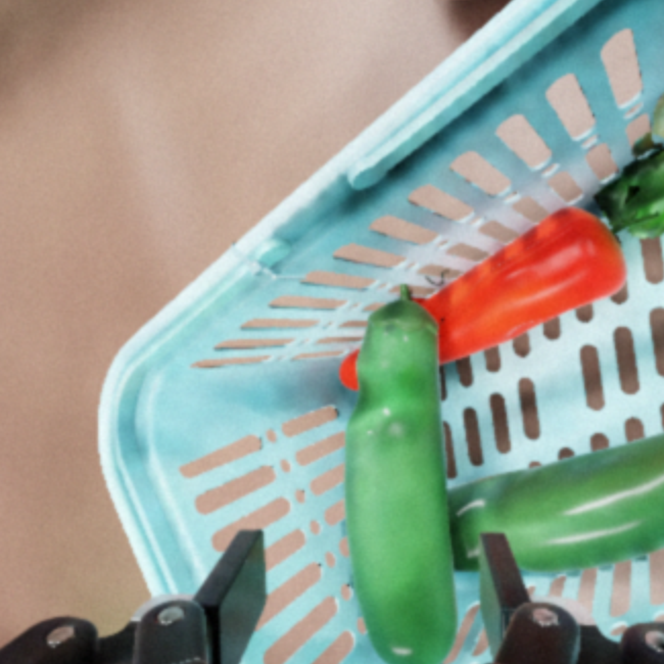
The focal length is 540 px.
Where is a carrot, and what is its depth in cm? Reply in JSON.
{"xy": [552, 256], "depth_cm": 22.9}
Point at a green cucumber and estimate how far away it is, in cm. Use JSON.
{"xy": [378, 489], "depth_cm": 23.8}
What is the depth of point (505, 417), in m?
0.292
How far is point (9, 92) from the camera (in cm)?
48.4
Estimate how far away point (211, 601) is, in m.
0.113
